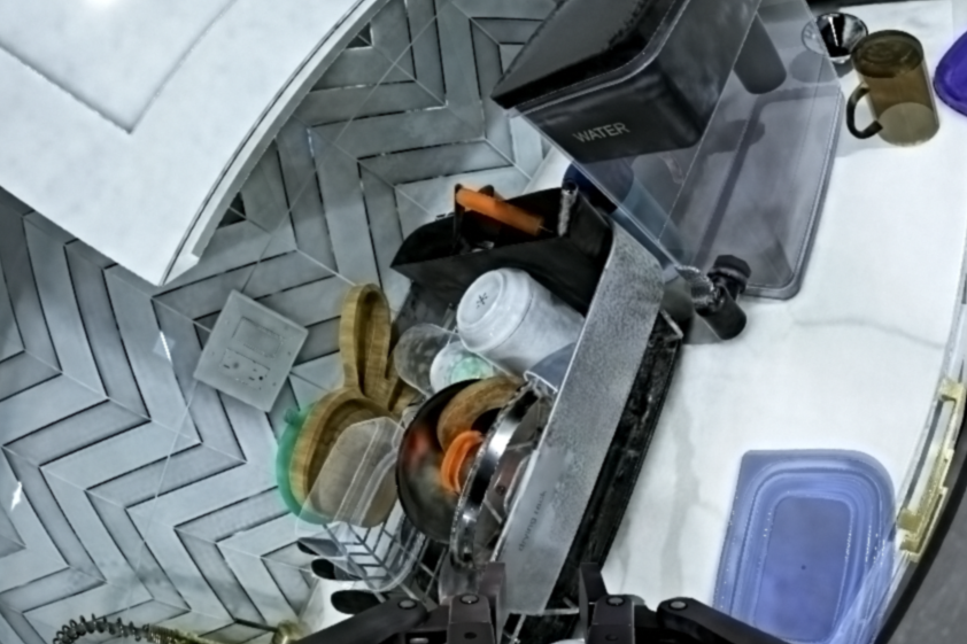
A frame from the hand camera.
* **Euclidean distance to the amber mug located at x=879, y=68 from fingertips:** 43 cm.
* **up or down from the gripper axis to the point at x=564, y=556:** Down.
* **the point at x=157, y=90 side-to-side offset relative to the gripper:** Left 26 cm.
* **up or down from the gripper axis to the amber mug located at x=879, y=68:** Up.
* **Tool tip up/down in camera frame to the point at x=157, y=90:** Up.
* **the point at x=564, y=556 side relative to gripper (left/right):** Right.
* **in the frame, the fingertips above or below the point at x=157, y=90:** Below.
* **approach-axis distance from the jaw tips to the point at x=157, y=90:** 2 cm.
